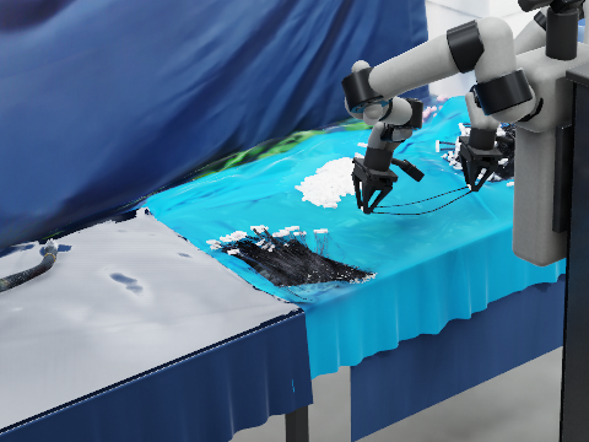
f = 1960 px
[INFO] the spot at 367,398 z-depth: 406 cm.
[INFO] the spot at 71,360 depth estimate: 368 cm.
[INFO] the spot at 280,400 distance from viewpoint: 387 cm.
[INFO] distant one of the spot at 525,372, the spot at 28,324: The spot at 525,372.
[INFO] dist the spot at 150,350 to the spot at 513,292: 94 cm.
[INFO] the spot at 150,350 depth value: 371 cm.
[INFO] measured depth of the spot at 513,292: 426 cm.
